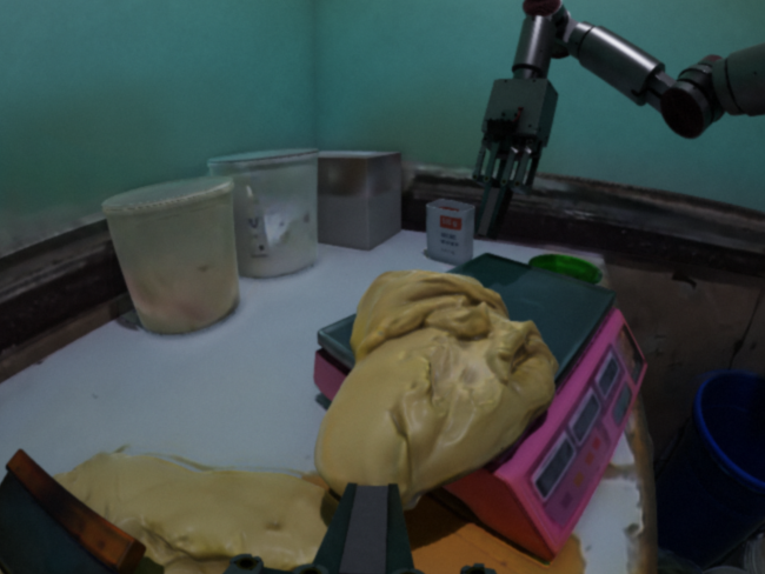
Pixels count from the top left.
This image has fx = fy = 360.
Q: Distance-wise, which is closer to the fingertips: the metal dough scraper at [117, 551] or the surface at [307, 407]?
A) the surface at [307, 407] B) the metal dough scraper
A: B
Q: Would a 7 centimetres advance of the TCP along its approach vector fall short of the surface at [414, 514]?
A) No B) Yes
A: B
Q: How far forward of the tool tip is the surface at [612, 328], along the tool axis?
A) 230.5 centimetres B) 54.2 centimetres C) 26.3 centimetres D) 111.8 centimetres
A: C
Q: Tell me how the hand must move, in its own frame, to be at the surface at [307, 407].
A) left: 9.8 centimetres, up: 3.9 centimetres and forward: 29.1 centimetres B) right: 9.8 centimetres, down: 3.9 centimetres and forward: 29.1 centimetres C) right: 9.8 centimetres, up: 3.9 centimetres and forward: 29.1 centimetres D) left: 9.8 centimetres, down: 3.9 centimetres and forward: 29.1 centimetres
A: D
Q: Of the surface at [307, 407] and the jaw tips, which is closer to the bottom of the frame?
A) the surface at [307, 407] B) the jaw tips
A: B
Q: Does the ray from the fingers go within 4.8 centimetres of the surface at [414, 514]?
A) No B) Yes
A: A
